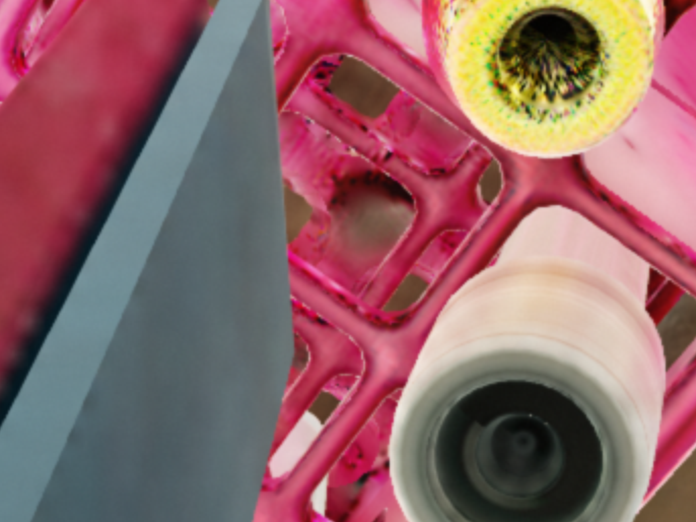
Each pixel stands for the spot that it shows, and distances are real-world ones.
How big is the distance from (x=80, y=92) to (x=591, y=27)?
48 mm

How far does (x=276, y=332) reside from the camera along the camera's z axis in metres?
0.093

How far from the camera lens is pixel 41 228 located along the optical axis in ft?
0.216

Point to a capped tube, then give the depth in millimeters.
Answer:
(471, 458), 108 millimeters

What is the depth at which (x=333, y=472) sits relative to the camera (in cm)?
23.3

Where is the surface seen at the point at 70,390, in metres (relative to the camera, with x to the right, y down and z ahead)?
(-0.008, 0.004, 0.054)

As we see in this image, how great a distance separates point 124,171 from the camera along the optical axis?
7.3 cm

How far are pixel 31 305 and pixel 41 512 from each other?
0.013m

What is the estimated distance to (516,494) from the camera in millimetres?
108

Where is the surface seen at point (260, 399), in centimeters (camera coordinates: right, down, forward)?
(-0.4, 0.6, 8.8)

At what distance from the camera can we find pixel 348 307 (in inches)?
5.85

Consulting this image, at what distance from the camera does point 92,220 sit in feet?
0.223

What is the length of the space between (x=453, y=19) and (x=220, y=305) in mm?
46

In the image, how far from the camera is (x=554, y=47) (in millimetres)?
122
